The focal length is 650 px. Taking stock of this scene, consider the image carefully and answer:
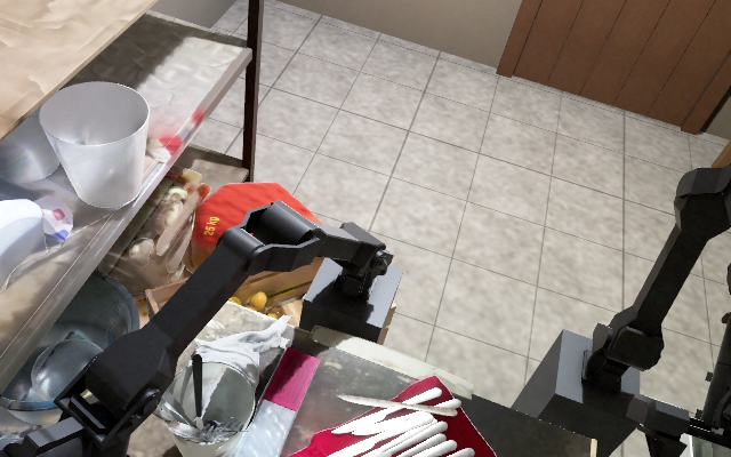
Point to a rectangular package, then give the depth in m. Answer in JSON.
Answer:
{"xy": [262, 437], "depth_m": 0.905}

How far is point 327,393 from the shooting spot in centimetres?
98.5

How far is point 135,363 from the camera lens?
666mm

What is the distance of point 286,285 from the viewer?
176.7 cm

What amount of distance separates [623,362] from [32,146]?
3.700 feet

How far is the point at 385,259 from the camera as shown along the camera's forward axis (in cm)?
105.6

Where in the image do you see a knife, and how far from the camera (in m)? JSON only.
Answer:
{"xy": [417, 438], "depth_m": 0.951}

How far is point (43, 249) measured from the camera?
3.969ft

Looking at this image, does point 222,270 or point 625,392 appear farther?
point 625,392

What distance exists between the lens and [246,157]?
2.059 m

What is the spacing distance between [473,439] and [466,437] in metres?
0.011

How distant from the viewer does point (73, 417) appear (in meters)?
0.655

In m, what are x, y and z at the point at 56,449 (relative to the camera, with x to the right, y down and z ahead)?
(-0.295, 0.211, 0.624)

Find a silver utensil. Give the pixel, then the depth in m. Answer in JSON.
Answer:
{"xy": [346, 454], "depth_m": 0.915}

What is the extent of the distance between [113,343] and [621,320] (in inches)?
28.41

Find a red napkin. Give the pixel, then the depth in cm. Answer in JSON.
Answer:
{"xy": [460, 424], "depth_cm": 98.6}

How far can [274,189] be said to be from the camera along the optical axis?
5.609 ft

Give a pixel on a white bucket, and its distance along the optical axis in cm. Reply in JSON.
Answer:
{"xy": [103, 123], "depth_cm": 133.0}

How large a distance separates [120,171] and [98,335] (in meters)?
0.559

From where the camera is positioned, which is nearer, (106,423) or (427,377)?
(106,423)

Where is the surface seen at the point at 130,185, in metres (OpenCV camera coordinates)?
(-0.465, -0.085, 1.295)

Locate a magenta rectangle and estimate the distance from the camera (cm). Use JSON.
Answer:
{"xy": [292, 391], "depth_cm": 95.8}

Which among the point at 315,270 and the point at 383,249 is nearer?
the point at 383,249
